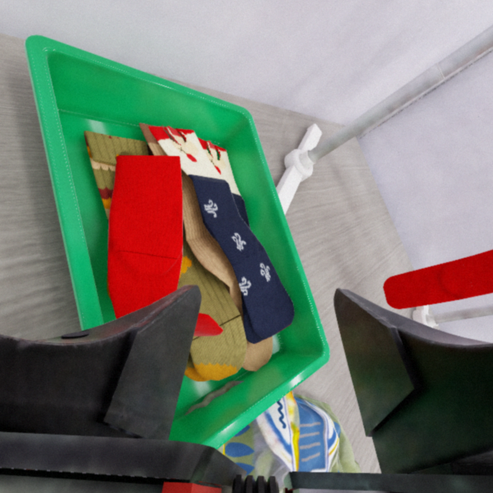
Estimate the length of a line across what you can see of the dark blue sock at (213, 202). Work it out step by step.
True size ≈ 28.8 cm
Opposite edges: (176, 129), (280, 331)
Size in pixels = √((280 − 176)² + (331 − 129)²) = 227 px
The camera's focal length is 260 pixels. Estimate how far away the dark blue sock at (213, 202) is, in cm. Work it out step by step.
Depth = focal length × true size / size in pixels = 260 × 28.8 / 227 = 33.0 cm
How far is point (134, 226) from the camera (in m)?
0.240
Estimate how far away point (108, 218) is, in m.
0.247
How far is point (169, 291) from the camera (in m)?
0.248
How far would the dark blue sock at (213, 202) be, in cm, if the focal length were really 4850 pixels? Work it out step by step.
Depth = focal length × true size / size in pixels = 4850 × 28.8 / 227 = 615.3 cm
